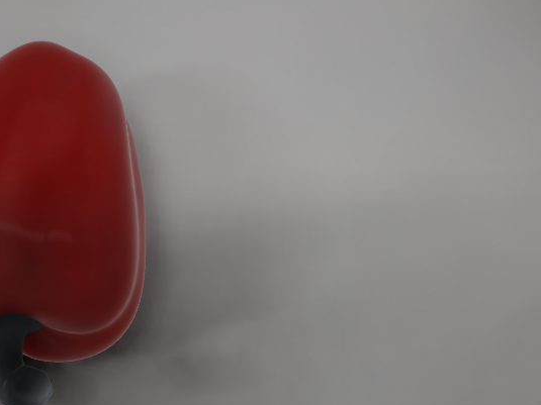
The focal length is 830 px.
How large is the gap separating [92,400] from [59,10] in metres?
0.13

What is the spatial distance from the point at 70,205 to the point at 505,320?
0.380 feet

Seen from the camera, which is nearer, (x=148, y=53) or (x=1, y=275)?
(x=1, y=275)

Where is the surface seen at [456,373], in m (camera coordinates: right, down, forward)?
(0.048, 0.044, 0.215)

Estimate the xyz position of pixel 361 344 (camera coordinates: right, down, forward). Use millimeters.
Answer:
(24, 38, 220)

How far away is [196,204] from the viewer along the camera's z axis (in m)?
0.24

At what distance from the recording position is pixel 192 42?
26.1cm

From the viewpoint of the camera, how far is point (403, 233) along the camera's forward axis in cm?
23.1

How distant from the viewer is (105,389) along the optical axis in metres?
0.22

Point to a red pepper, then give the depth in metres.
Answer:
(48, 158), 0.189 metres

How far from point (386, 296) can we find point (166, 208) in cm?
6.7

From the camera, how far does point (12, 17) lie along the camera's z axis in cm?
27.0

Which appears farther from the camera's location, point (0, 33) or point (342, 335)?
point (0, 33)

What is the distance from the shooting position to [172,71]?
0.26m

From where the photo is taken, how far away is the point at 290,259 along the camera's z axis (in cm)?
23.0

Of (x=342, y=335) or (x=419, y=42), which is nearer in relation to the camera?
(x=342, y=335)

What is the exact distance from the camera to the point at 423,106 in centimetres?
24.6

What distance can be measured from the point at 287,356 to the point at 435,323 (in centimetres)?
4.0
